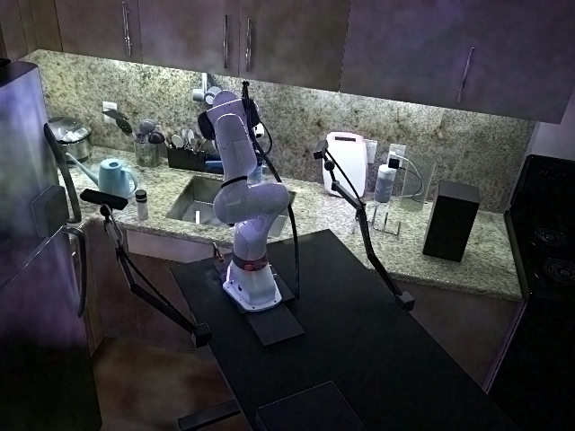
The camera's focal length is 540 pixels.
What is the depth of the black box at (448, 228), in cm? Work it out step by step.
Actual size ≈ 32.2 cm
Edges: (441, 258), (461, 183)
Apparent size = √((461 − 441)² + (258 − 183)²) = 78 px
Distance from the camera = focal length × actual size ÷ apparent size = 540 × 32.2 ÷ 78 = 222.9 cm
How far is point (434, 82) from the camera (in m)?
2.05
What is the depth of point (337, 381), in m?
1.62
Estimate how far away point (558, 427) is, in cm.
240.0
